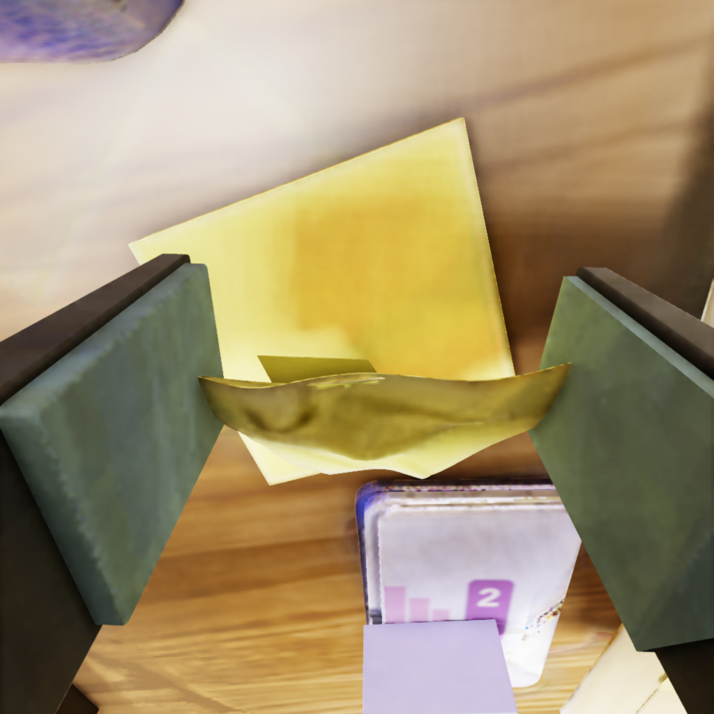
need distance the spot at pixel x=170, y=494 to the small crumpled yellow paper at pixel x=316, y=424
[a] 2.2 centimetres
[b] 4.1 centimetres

[a]

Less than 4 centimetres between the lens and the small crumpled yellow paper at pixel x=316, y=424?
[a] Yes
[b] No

[b]

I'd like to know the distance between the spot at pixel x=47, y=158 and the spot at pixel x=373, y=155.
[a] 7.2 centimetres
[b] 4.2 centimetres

[a]

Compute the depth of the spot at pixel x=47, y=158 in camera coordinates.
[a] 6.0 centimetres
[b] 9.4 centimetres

[b]

